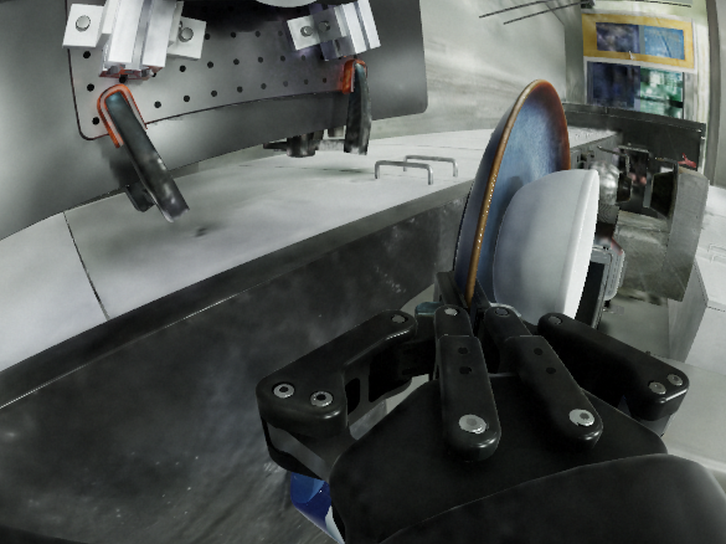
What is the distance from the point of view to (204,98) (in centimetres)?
25.6

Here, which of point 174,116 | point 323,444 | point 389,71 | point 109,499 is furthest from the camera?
point 389,71

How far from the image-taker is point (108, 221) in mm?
473

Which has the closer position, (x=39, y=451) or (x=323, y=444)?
(x=323, y=444)

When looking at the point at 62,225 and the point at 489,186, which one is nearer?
the point at 489,186

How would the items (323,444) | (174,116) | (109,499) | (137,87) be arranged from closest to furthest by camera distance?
(323,444)
(109,499)
(137,87)
(174,116)

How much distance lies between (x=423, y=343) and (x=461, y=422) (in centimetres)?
4.9

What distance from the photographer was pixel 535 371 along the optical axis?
0.274 feet

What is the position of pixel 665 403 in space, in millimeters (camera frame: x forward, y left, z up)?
(72, -83, -37)

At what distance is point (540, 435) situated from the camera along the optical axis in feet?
0.233

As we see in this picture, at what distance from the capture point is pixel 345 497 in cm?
6.1

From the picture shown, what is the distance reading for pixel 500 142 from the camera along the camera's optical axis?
135mm

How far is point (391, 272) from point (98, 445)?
0.877 ft

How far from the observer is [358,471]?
0.065m

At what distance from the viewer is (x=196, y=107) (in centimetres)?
25.4

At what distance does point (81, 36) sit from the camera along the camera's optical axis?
0.522ft

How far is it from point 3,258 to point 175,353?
18.71 inches

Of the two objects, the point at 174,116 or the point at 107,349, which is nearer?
the point at 107,349

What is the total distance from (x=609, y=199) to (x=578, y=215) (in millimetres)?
1135

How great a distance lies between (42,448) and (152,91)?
25.0 centimetres

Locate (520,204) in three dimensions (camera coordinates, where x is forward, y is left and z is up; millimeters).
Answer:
(190, -89, 38)

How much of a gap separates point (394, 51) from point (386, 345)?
0.443m

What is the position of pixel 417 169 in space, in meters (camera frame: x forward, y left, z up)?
(0.643, -0.099, 0.186)
